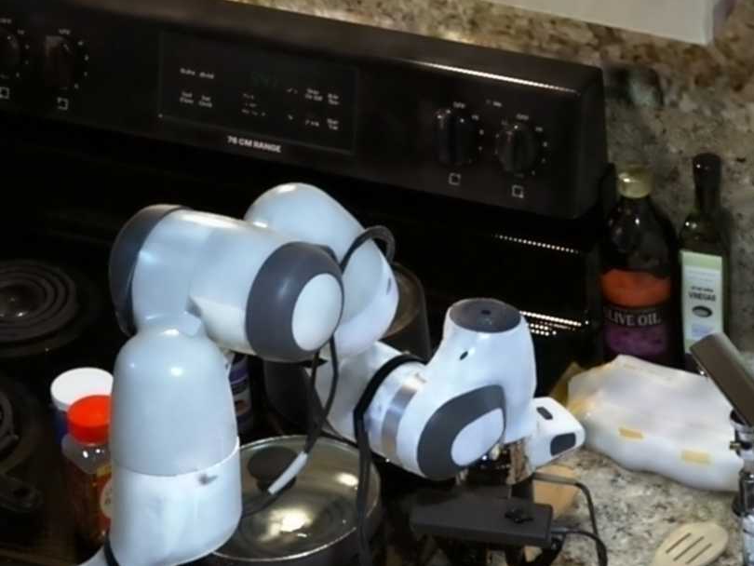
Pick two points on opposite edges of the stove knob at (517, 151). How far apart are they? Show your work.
Actual size ≈ 4.9 cm
Endpoints: (517, 123), (517, 170)
Size in pixels = 170 - 123 = 47 px
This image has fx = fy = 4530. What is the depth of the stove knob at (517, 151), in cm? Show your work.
Depth = focal length * actual size / size in pixels = 4530 * 4.9 / 47 = 472.3 cm
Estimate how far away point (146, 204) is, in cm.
501.7
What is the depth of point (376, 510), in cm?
457.4
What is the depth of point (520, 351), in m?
4.271
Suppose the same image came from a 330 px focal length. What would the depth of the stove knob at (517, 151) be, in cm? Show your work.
Depth = focal length * actual size / size in pixels = 330 * 4.9 / 47 = 34.4 cm
